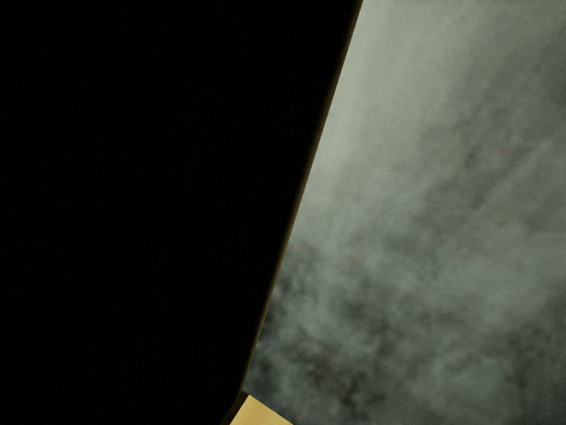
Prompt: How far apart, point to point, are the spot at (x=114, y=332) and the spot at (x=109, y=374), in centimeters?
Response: Approximately 9.8 cm.

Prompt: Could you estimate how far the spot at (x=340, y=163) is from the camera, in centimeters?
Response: Depth: 112.3 cm.

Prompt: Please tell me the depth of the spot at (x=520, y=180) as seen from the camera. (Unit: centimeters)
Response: It's roughly 92.8 cm from the lens.

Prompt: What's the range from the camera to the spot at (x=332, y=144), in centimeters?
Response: Maybe 110.4 cm.

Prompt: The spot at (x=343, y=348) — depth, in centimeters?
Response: Somewhere near 153.1 cm.

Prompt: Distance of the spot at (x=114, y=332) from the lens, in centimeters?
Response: I'd say 59.4 cm.

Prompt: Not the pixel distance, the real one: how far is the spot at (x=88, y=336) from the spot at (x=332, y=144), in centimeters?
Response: Roughly 76.1 cm in a straight line.

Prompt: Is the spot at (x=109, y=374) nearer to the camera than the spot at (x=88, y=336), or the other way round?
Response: The spot at (x=88, y=336) is closest.

